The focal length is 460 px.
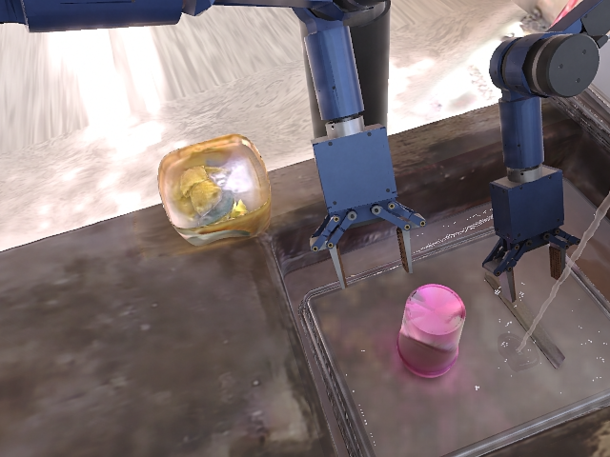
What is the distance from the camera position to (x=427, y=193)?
831 mm

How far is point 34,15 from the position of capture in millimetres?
295

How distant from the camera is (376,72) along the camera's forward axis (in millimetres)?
812

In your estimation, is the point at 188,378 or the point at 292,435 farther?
the point at 188,378

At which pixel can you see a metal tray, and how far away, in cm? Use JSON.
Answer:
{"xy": [495, 446], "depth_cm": 63.8}

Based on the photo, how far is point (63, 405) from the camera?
24.65 inches

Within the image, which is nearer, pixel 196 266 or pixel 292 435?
pixel 292 435

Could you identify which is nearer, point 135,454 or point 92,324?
point 135,454

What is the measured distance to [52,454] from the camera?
587 millimetres

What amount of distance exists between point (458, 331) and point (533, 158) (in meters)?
0.242

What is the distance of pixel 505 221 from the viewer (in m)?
0.620

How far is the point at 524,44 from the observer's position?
50.3 cm

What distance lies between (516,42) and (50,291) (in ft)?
2.507

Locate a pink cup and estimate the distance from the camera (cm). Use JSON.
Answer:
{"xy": [428, 328], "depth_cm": 60.1}

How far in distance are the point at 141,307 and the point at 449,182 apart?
22.30 inches

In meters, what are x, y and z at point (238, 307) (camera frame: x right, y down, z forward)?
(-0.100, 0.118, 0.690)

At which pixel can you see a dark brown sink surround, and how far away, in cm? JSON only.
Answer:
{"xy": [286, 232], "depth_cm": 78.4}

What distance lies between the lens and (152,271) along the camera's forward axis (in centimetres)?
75.1

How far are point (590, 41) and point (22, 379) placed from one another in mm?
829

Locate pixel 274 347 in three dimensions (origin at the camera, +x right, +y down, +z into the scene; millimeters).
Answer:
(-42, 168, 642)
